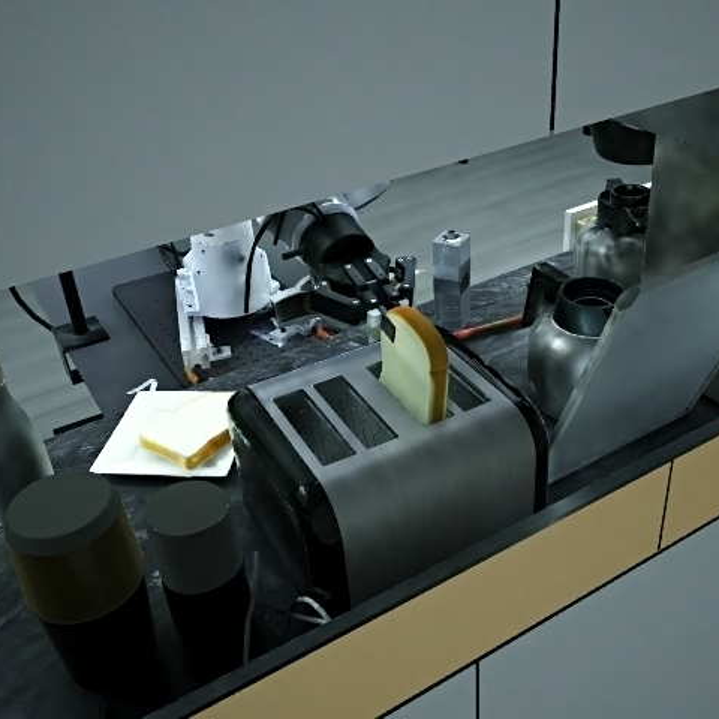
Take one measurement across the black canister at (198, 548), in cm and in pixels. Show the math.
Actual size ≈ 18.7 cm
Opposite edges: (179, 482), (229, 657)
Size in the image = sqrt((229 - 179)^2 + (657 - 482)^2) = 182 px
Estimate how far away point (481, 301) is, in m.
1.458
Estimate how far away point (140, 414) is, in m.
1.212
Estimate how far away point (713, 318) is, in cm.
94.4
